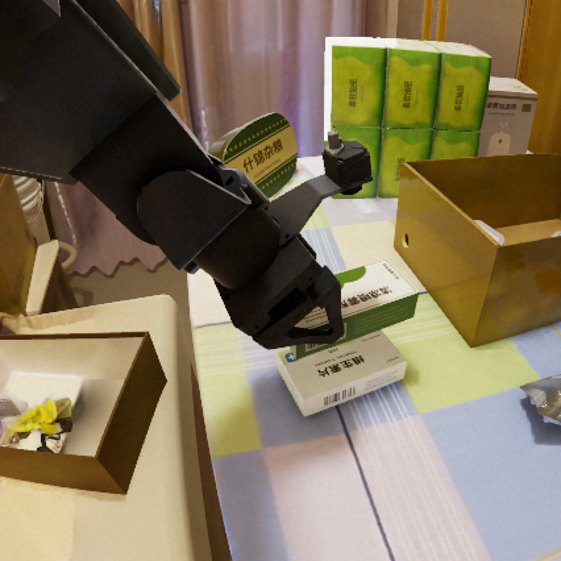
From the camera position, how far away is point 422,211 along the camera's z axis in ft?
1.624

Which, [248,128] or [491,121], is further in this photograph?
[491,121]

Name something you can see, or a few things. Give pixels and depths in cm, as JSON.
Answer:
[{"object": "green white spray carton", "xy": [368, 304], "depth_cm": 34.4}]

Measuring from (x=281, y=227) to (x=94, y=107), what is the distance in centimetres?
15.8

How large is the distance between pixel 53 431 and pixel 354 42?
2.699 feet

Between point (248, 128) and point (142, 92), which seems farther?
point (248, 128)

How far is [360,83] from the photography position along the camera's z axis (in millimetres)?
585

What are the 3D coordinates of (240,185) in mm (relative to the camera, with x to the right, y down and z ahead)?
(-24, -56, 252)

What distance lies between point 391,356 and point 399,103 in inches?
15.85

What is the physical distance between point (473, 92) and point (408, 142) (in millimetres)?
133

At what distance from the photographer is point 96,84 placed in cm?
13.6

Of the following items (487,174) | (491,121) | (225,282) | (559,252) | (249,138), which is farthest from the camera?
(491,121)

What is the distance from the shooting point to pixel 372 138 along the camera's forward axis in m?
0.644

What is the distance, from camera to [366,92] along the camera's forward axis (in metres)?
0.594

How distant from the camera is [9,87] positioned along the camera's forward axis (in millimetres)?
76

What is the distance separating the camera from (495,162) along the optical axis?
550 millimetres

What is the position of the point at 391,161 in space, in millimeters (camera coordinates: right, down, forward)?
(177, -193, 665)

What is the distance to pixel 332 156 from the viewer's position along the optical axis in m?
0.271
